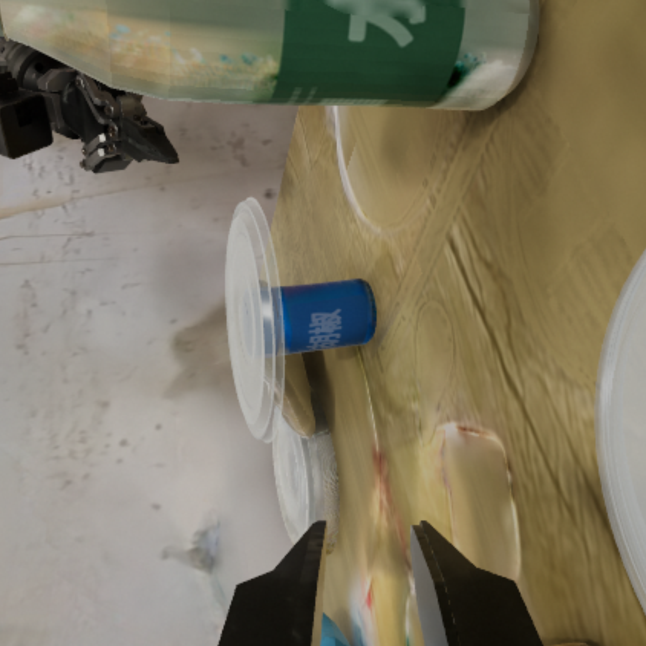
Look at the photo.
<question>Give the depth of the green water bottle near (429, 46) relative to the camera. Measure in cm.</question>
<answer>20.3 cm.</answer>
<question>Camera distance of the blue shaker near (303, 326) (cm)?</question>
<answer>37.2 cm.</answer>
<question>Identify the one closer to the camera: the point at (259, 95) or the point at (138, 17).</question>
<answer>The point at (138, 17).</answer>
